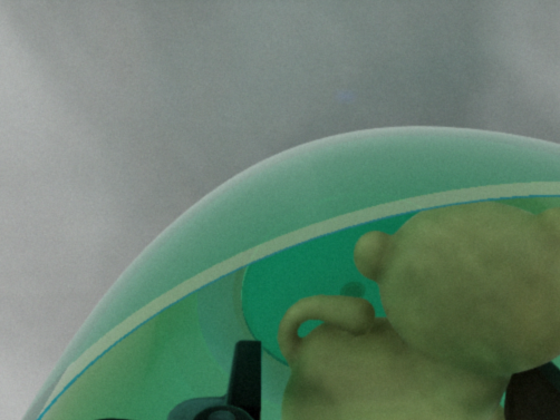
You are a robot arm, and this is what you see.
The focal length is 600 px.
The spot at pixel (317, 418) has a depth from the camera of 158 millimeters.
The spot at pixel (136, 148) lies at roughly 149 millimeters from the camera.
From the lens, the spot at pixel (280, 103) is about 146 millimeters away.
The estimated depth of the spot at pixel (167, 70) from the camera is 140 millimeters.
Measured from the camera, the spot at pixel (557, 393) is 134 millimeters away.
The distance from the camera to the spot at pixel (437, 360) is 143 millimeters.
